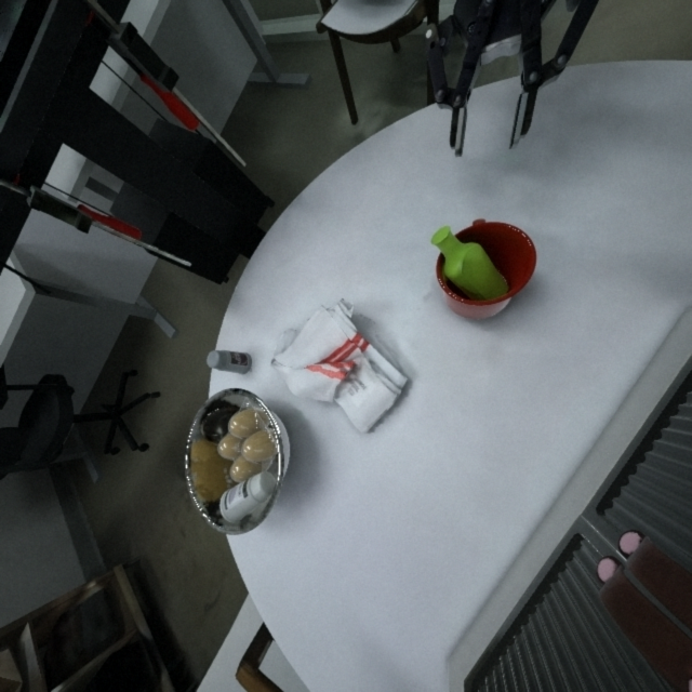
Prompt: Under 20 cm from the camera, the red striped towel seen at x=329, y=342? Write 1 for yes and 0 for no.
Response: 0

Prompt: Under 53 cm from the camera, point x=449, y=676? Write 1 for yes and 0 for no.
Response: 1

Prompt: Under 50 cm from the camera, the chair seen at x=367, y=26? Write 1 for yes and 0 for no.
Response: 0

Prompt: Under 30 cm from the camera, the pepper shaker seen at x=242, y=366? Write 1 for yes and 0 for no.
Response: 0

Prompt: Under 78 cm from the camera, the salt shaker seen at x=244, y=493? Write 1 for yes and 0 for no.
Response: 1

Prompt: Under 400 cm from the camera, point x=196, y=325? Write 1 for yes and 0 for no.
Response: 1

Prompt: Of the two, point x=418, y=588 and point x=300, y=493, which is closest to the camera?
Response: point x=418, y=588

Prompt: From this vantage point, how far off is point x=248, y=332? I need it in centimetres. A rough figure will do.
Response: 49

